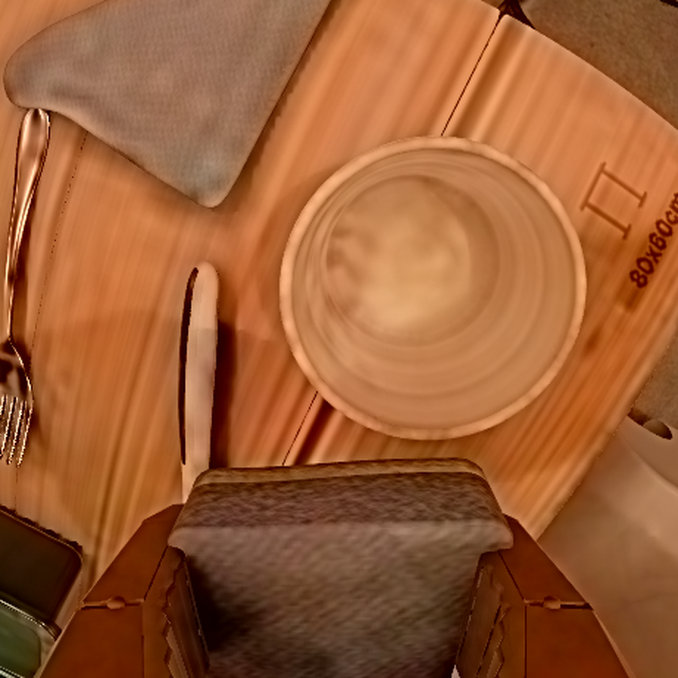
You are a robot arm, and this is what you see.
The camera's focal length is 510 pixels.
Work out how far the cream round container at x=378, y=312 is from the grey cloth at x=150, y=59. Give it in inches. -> Roughly 5.9 in in a straight line.
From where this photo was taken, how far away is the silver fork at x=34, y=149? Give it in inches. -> Looks like 7.9 in.
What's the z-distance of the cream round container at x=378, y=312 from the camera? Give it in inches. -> 8.8 in or so.
